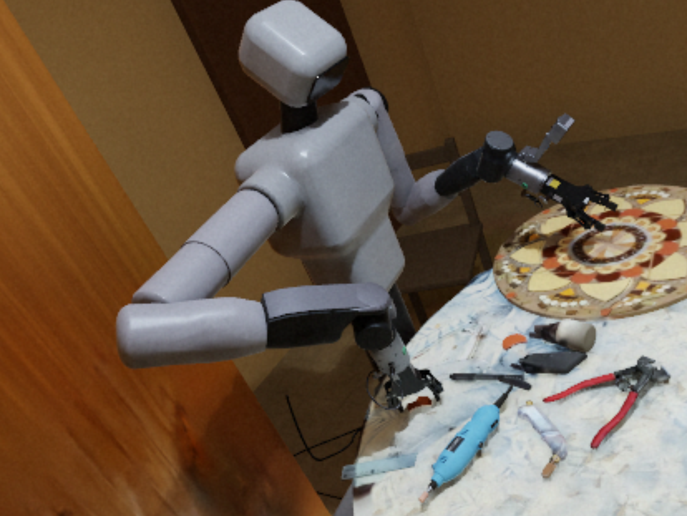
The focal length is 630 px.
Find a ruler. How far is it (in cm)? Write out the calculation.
Position in the image: (384, 467)
Opposite edges: (342, 473), (416, 459)
Span in pixels = √((416 − 342)² + (473 − 459)²) = 75 px
Physical span ≈ 13.7 cm
Distance = focal length × physical span / span in pixels = 630 × 13.7 / 75 = 115.1 cm
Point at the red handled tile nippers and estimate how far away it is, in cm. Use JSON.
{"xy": [661, 374], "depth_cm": 103.2}
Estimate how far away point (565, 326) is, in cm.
116.7
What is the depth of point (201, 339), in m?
0.851
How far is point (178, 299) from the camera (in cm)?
87.7
